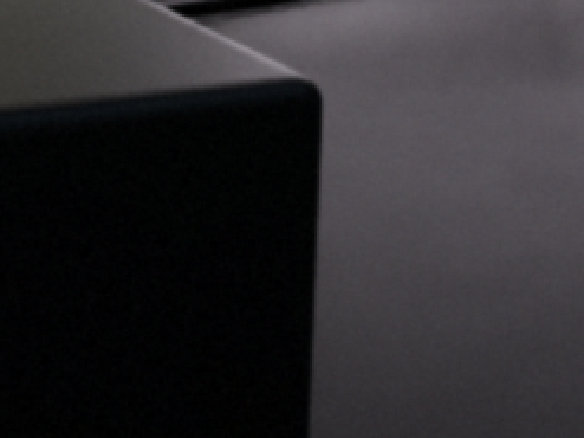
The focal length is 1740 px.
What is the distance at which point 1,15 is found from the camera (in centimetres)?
27.2

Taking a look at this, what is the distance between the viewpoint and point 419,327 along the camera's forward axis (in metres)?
0.34

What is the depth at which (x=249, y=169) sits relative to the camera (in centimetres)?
23.9

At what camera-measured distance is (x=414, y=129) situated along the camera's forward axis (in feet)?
1.54

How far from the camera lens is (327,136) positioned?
1.510 ft

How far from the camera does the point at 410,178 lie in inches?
16.84

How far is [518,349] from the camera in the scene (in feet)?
1.08

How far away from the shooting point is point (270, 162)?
241 millimetres

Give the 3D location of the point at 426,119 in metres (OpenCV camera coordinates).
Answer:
(0.037, -0.027, 0.479)

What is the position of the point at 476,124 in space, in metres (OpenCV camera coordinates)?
(0.051, -0.026, 0.476)
